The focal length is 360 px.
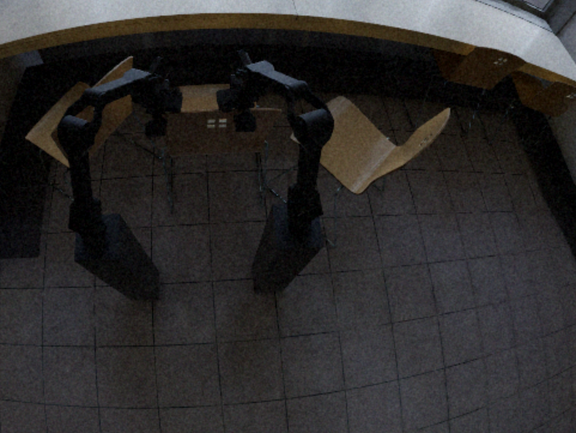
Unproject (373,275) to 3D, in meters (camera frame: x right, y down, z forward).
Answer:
(0.454, 0.306, 1.832)

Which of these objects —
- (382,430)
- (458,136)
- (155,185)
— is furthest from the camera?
(458,136)

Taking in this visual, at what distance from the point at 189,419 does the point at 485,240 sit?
2.011 metres

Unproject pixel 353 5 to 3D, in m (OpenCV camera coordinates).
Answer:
(0.355, -1.072, 1.578)

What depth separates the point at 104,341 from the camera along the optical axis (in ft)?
4.773

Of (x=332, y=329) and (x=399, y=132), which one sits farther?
(x=399, y=132)

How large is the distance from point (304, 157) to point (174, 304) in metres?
1.127

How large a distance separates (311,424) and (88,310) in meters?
1.223

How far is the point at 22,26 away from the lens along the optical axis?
1.215 meters

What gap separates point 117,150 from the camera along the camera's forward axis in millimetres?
1844

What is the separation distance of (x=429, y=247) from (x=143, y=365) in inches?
65.42

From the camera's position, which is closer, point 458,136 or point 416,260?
point 416,260

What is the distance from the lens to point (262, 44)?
2.097 m

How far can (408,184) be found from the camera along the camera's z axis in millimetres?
2102

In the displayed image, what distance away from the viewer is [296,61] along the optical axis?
227.9 centimetres

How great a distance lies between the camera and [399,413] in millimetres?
1573

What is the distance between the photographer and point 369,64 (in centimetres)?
236.3

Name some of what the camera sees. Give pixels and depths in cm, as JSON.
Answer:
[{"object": "wooden chair", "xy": [368, 150], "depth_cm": 159.3}]
